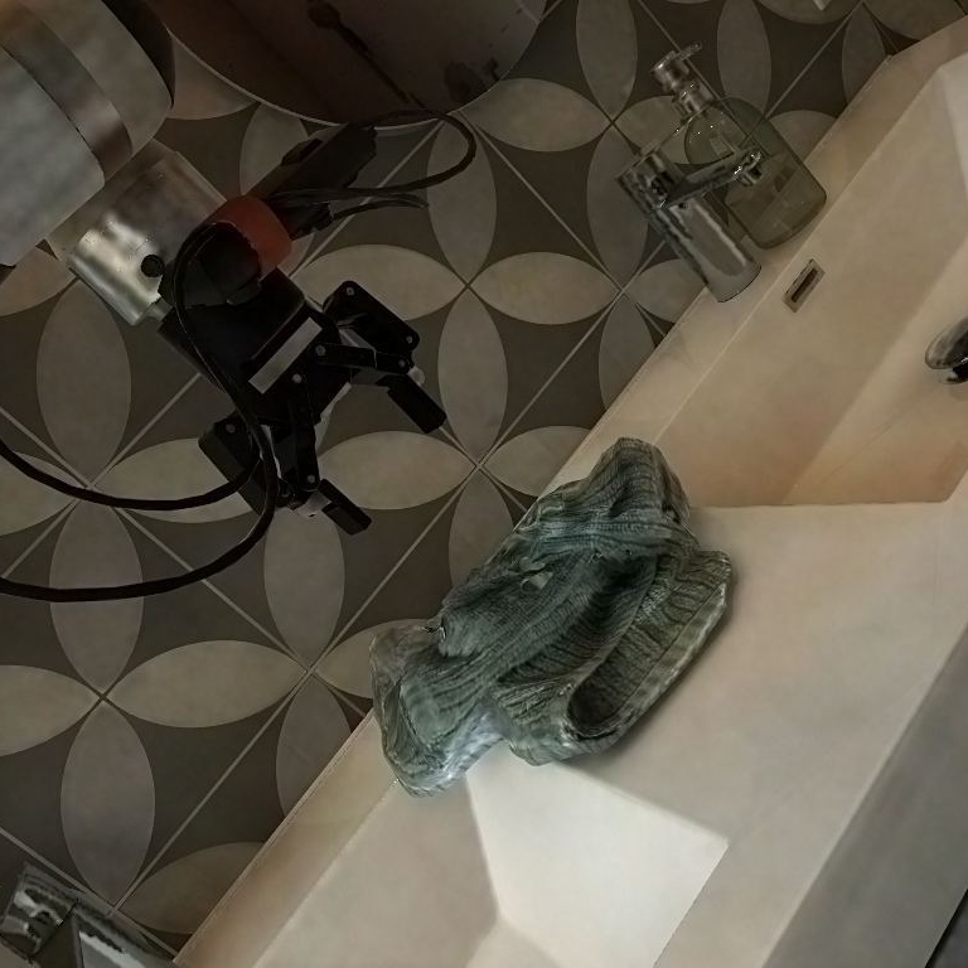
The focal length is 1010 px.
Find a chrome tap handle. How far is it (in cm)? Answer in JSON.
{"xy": [642, 175], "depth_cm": 86.9}
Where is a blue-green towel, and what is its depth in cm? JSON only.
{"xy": [472, 685], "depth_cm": 60.4}
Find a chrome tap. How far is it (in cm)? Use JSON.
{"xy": [711, 264], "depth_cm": 89.9}
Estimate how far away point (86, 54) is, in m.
0.42
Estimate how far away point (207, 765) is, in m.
0.78
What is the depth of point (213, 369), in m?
0.41
